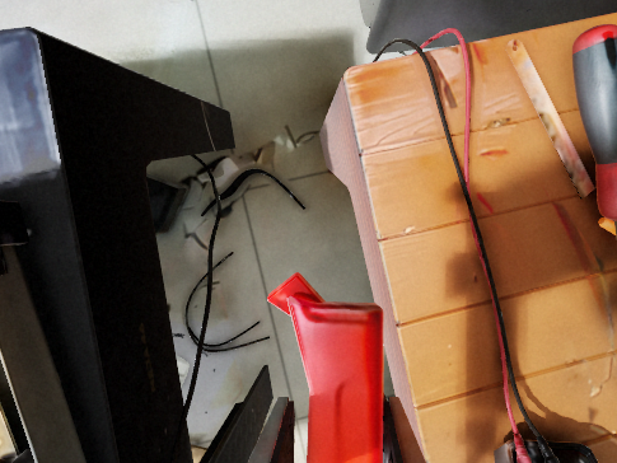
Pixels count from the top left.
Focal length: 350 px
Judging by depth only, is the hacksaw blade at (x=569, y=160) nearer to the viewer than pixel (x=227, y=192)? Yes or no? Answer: yes
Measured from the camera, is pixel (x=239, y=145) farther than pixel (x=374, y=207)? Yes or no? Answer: yes
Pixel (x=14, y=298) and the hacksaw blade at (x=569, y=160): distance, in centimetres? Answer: approximately 34.9 centimeters
